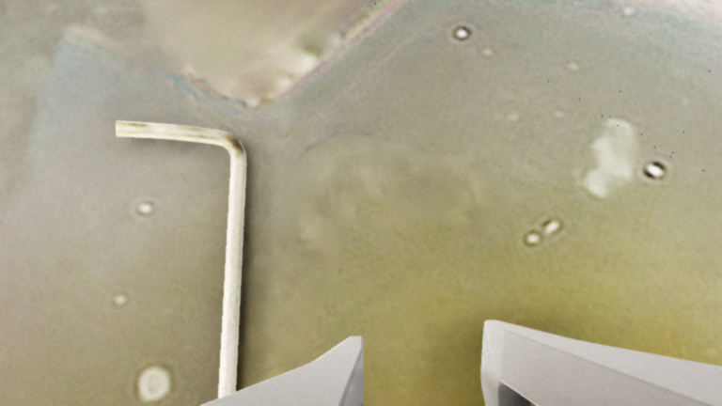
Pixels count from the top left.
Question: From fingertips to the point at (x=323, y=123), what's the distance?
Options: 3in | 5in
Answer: 3in

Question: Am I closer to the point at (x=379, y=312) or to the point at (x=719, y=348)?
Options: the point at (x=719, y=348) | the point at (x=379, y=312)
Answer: the point at (x=379, y=312)

